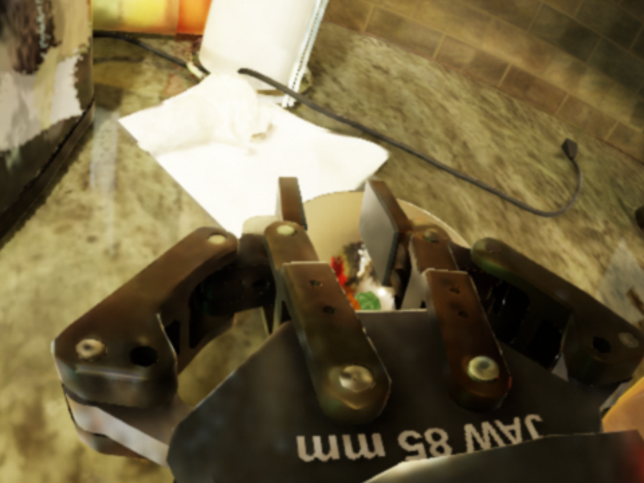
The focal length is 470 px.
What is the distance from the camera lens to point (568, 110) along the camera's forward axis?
0.597 m

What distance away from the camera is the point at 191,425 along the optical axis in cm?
6.9

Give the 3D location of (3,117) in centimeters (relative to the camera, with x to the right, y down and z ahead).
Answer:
(-15.4, -5.7, 18.3)

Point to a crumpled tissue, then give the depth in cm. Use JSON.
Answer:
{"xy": [231, 95], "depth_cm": 32.7}

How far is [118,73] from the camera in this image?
0.350 meters

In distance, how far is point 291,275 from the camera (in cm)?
9.8

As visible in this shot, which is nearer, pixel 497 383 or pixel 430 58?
pixel 497 383

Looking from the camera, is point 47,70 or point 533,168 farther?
point 533,168

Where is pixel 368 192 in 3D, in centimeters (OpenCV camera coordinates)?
(1.7, -1.7, 16.5)

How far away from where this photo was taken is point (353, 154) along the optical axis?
0.360 metres

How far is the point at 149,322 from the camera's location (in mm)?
85

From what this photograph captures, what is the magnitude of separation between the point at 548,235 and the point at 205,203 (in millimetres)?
299

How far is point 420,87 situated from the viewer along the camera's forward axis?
0.510m

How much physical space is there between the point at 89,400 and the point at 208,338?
0.046 meters

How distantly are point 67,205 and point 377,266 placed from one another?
0.195 metres

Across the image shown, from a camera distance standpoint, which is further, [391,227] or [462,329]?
[391,227]

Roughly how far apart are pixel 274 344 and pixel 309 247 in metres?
0.035

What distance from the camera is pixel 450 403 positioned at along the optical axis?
79mm
